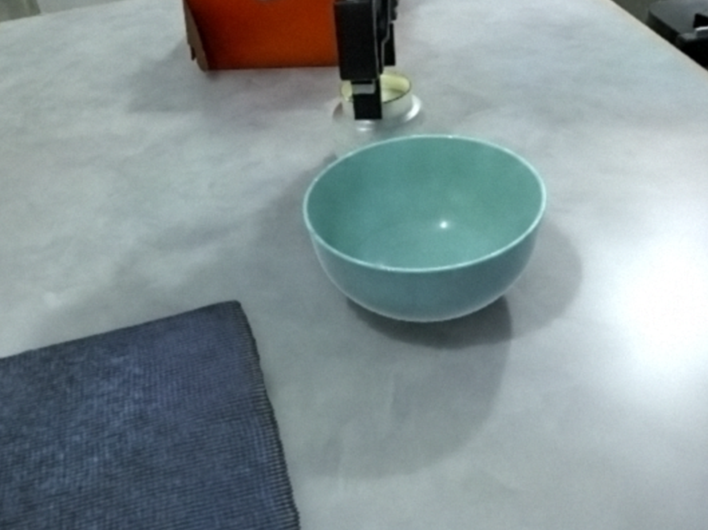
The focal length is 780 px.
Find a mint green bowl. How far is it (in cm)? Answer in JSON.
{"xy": [427, 193], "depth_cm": 56.2}
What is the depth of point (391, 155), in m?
0.552
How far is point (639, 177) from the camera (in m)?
0.599
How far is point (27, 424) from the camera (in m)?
0.471
